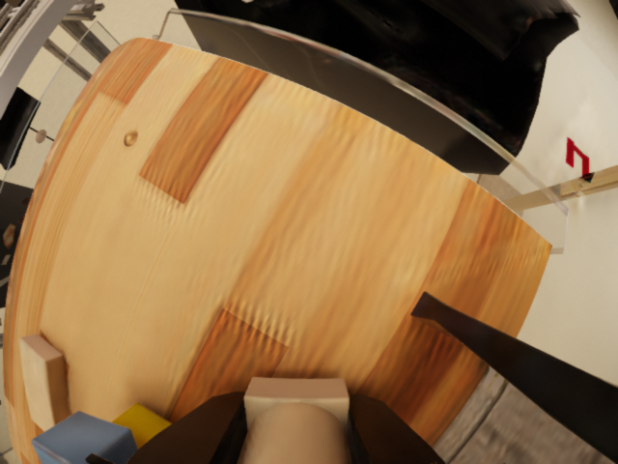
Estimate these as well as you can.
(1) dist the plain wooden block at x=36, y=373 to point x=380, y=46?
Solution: 35.3 centimeters
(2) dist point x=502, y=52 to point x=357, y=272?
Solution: 17.0 centimeters
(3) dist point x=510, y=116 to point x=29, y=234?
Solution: 41.4 centimeters
